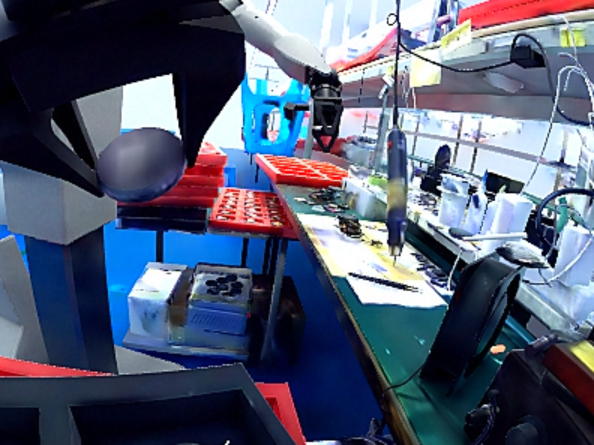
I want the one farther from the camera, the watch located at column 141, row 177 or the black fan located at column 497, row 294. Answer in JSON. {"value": "black fan"}
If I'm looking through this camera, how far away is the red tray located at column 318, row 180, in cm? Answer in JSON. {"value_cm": 113.8}
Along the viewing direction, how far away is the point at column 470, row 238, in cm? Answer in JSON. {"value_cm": 36.6}
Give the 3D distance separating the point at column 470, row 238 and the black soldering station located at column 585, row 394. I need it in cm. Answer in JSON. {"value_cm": 24.8}
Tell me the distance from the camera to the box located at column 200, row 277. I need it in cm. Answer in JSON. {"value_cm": 132.8}
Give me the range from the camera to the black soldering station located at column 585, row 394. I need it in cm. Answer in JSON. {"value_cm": 13.2}
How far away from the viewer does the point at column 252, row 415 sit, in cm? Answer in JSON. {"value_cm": 19.8}
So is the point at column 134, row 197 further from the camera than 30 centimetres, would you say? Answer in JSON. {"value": false}
